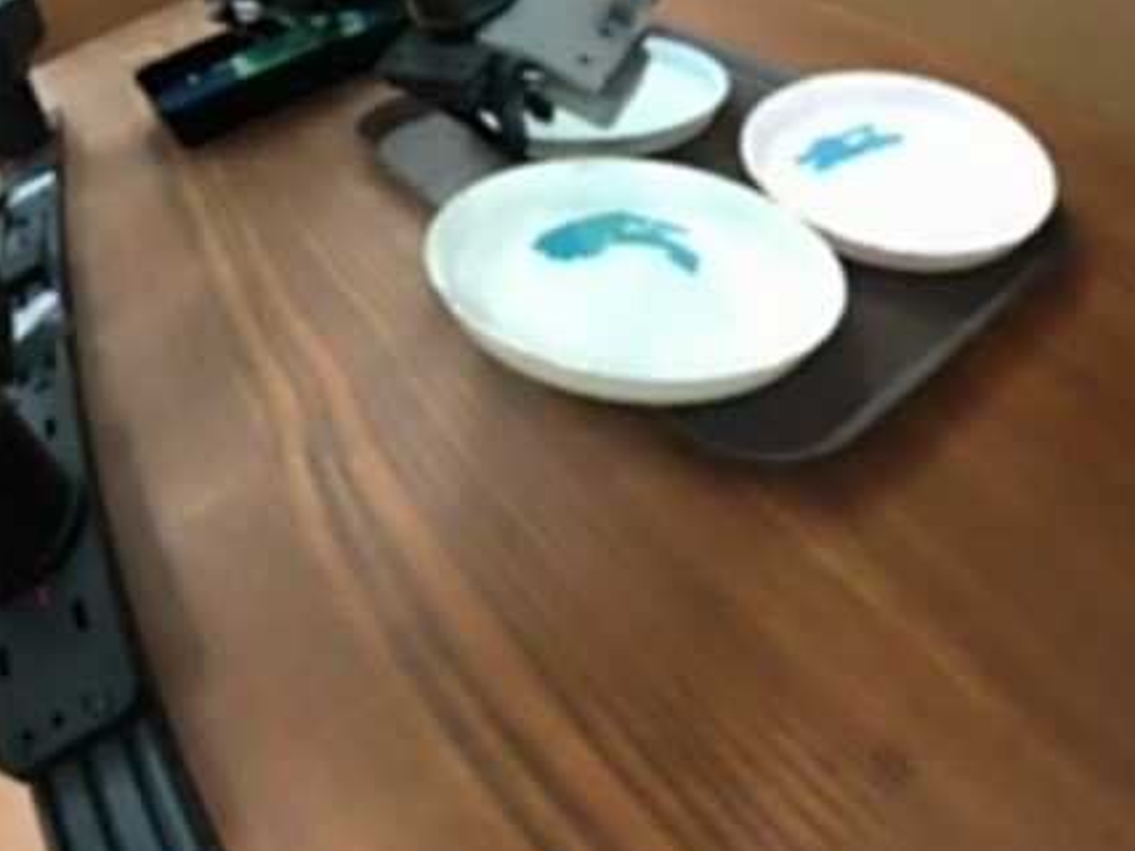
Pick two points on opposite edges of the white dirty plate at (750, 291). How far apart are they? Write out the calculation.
Real span ≈ 18.1 cm
Edge pixels: (428, 239), (836, 321)
Span in the image = sqrt((836 - 428)^2 + (321 - 239)^2) = 416 px
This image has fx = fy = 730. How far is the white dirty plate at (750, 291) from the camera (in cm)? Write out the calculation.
Distance = focal length * real span / span in the image = 730 * 18.1 / 416 = 31.8 cm
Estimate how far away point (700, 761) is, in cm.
20.2
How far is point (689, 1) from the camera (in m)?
0.68
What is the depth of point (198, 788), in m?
0.19
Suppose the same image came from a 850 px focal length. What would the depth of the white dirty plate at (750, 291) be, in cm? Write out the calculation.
Distance = focal length * real span / span in the image = 850 * 18.1 / 416 = 37.0 cm
